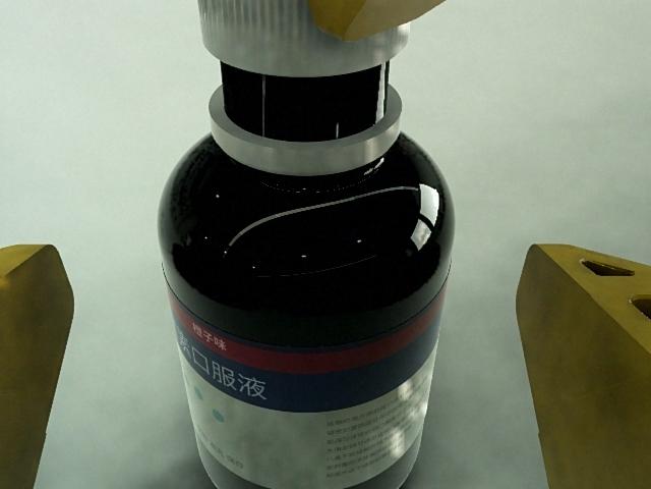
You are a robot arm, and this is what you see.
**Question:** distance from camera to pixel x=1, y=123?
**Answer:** 24.8 cm or so.

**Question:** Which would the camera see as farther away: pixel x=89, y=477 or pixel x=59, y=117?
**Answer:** Pixel x=59, y=117, it's more distant.

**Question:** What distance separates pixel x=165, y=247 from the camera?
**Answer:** Somewhere near 9.6 cm.

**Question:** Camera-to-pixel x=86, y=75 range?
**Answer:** 28.2 cm, roughly.

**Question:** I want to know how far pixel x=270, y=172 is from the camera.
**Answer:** I'd estimate 8.8 cm.

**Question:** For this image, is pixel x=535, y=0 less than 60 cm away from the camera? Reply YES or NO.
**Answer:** YES

